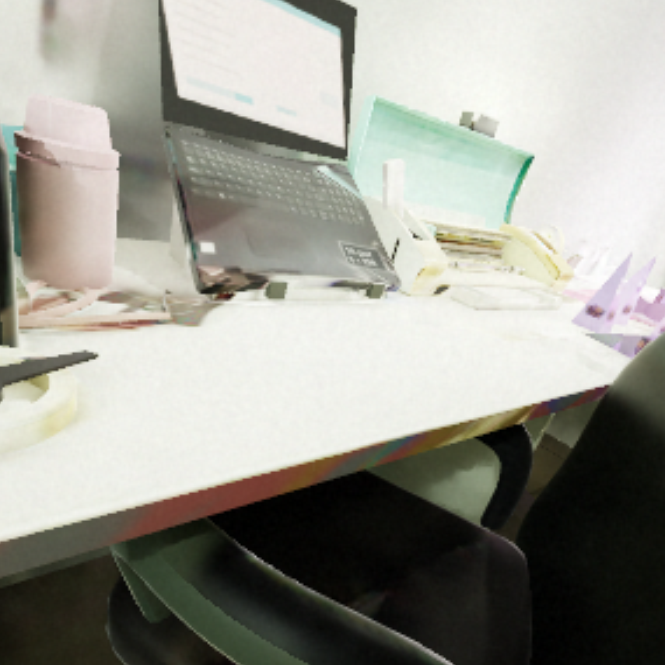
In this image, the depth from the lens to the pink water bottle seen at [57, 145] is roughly 448mm.
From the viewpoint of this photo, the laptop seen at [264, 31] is 775mm away.
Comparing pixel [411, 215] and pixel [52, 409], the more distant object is pixel [411, 215].
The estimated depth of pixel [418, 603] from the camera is 571mm.
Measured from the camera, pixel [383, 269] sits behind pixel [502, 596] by 183mm.
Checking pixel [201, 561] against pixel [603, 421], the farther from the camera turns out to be pixel [603, 421].
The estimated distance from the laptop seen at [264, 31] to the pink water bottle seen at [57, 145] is 443mm.
